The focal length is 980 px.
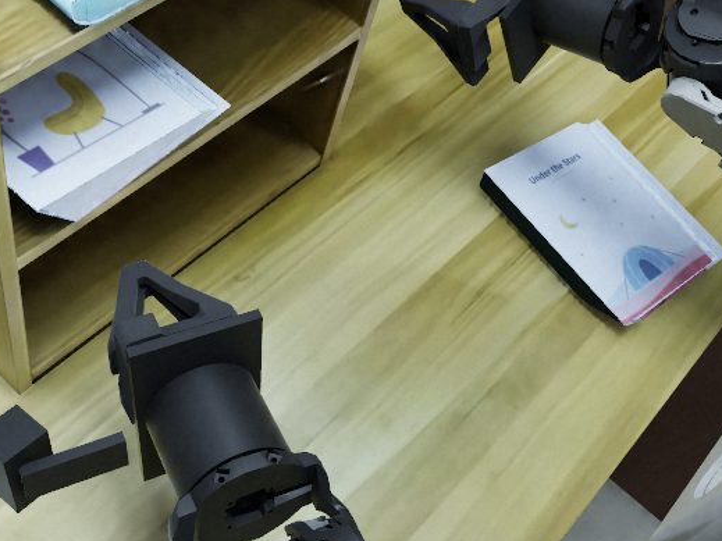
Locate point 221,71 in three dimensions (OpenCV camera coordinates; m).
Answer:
(-0.095, -0.136, 0.671)

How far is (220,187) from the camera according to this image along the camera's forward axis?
80.9 cm

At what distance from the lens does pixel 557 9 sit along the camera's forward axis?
2.081ft

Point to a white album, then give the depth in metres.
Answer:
[629, 234], 0.870 metres

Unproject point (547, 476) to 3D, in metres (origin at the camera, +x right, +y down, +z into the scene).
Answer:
(0.145, 0.161, 0.758)

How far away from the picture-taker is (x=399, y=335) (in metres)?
0.794

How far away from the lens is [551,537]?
28.88 inches

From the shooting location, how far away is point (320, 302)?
79.4 centimetres

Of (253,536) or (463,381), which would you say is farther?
(463,381)

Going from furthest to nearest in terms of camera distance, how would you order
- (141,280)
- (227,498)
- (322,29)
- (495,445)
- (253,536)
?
(495,445) → (322,29) → (141,280) → (253,536) → (227,498)

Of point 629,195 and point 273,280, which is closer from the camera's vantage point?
point 273,280

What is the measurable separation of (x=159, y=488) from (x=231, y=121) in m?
0.262

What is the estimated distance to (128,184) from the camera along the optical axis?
0.609 m

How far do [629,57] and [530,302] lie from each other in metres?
0.263

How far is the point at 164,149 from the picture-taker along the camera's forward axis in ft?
2.052

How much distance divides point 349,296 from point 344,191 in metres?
0.106

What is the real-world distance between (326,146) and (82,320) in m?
0.253

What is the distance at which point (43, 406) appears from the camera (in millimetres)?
702
